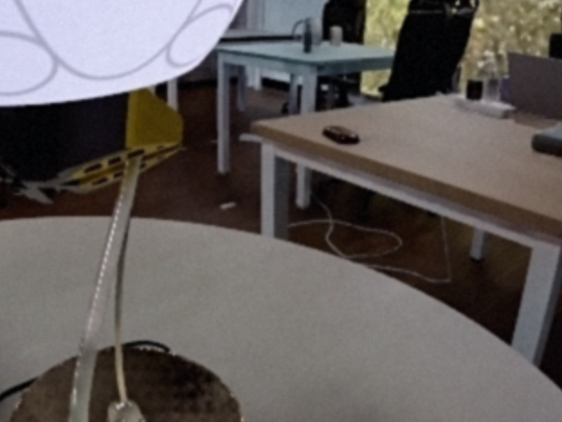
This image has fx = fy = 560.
the spot at x=480, y=305 farther than the spot at x=420, y=159 by: 893 millimetres
the spot at x=256, y=394 distance from lens: 459 millimetres
line length the spot at x=407, y=165 to the spot at x=480, y=305: 1145 millimetres
farther from camera (the spot at x=99, y=38 vs the spot at x=407, y=165): The spot at x=407, y=165
depth excess of the spot at x=388, y=165 over the spot at x=81, y=181: 749 millimetres
true distance the spot at x=256, y=394 to the spot at x=99, y=38: 384 millimetres
